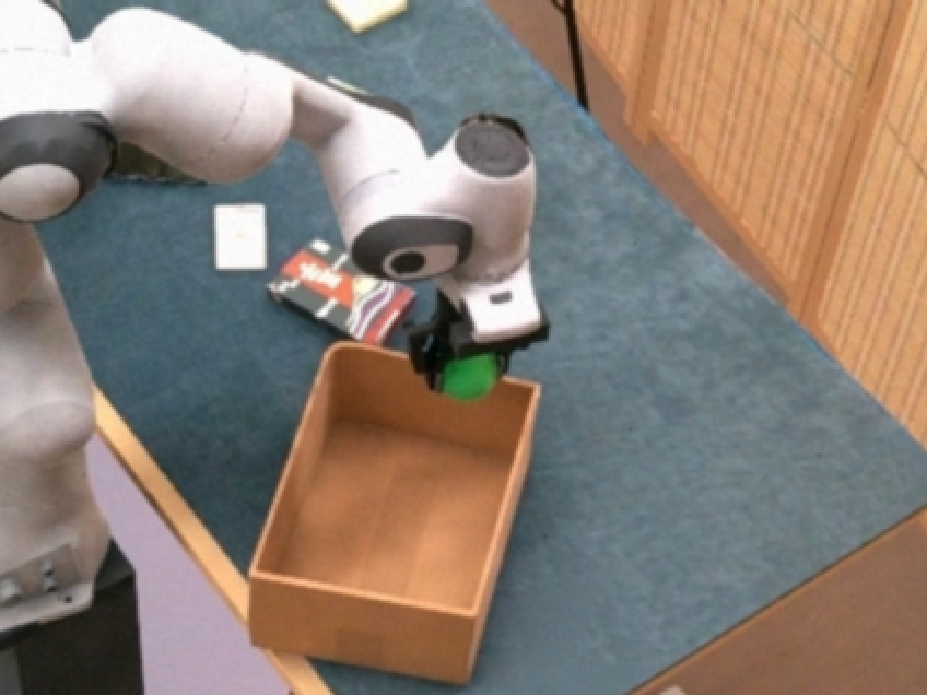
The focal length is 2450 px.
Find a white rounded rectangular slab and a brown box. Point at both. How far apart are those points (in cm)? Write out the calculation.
White rounded rectangular slab: at (239, 254), depth: about 275.7 cm
Brown box: at (442, 495), depth: about 259.0 cm
Difference in the image plane: about 35.4 cm
Depth difference = 275.7 - 259.0 = 16.7 cm
Total distance = sqrt(difference in the image plane^2 + depth difference^2) = sqrt(35.4^2 + 16.7^2) = 39.1 cm
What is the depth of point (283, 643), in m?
2.451
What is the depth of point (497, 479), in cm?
260.7
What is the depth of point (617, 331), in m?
2.744
